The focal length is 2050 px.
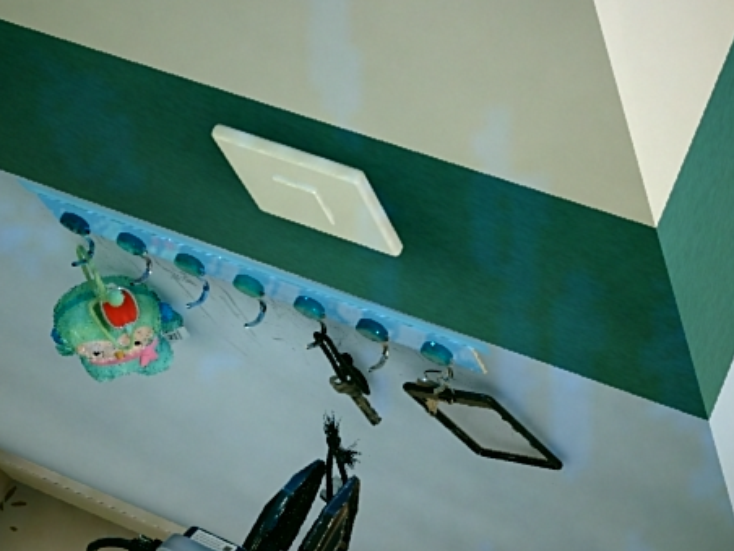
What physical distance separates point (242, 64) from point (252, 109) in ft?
0.17

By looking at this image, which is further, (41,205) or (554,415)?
(41,205)

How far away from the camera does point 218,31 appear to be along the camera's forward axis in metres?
0.92

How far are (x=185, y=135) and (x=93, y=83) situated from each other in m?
0.06

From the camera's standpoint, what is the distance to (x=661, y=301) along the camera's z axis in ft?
3.19

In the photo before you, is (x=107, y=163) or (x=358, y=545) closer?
(x=107, y=163)

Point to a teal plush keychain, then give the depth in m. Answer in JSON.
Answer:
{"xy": [111, 327], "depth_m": 1.363}

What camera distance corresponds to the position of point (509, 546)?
1.60 m

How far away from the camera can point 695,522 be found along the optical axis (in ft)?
4.25

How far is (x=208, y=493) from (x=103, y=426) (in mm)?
134

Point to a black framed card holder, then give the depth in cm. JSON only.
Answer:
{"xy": [476, 433], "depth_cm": 130.4}

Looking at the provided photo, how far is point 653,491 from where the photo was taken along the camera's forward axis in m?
1.27

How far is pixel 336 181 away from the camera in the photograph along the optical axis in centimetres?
100.0

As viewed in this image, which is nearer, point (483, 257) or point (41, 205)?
point (483, 257)

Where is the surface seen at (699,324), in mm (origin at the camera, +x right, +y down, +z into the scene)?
(165, 24, 1018)

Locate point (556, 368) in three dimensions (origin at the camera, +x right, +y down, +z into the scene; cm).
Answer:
(10.5, 5.1, 113.9)

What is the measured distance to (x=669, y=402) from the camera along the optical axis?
1103mm

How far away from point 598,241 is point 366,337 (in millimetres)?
306

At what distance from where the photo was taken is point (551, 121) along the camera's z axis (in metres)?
0.84

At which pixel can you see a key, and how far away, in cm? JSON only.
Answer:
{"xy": [356, 379], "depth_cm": 131.2}
